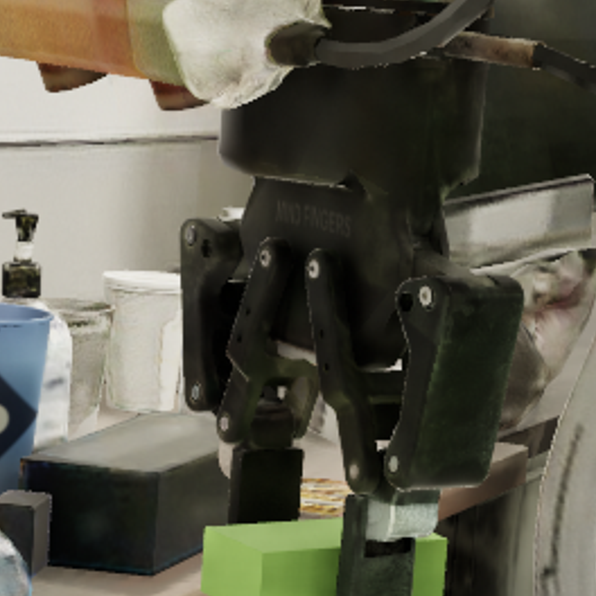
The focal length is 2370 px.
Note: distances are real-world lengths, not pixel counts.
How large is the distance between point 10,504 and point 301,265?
728mm

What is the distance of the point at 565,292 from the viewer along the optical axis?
211.6 centimetres

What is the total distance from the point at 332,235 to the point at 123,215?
6.347 ft

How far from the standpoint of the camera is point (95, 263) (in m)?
2.539

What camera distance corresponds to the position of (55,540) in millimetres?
1411

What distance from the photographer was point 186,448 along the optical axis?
148.2 centimetres

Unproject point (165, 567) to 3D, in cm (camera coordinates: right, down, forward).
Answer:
(-8.0, 16.3, 142.4)

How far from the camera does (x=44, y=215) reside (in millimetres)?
2431

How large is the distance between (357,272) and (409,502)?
65 millimetres

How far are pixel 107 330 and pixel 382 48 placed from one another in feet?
4.241

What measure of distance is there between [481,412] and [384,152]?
7.4 cm

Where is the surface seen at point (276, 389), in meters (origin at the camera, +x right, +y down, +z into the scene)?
(-0.007, 0.028, 0.727)

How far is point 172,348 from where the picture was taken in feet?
6.440

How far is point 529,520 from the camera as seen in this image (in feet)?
7.023

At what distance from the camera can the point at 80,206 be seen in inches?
98.24

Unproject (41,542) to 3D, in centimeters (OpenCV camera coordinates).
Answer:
(-15.1, 14.4, 139.1)

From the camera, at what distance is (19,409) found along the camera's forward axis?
4.719 ft

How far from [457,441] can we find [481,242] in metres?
1.765
